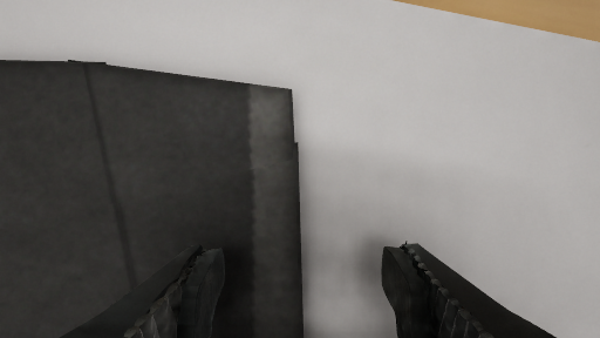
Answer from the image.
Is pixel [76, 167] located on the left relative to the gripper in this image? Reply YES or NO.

YES

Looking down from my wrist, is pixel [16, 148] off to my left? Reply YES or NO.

YES

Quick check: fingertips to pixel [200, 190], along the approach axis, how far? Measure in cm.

2 centimeters

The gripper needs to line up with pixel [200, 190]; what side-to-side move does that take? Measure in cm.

Left: 3 centimeters

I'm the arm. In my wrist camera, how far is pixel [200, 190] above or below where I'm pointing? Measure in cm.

Up: 1 centimeter

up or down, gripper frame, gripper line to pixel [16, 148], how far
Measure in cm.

Up: 2 centimeters

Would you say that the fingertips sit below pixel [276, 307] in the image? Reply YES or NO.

NO

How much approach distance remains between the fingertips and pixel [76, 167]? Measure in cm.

3 centimeters

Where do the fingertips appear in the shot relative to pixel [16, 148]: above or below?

Below

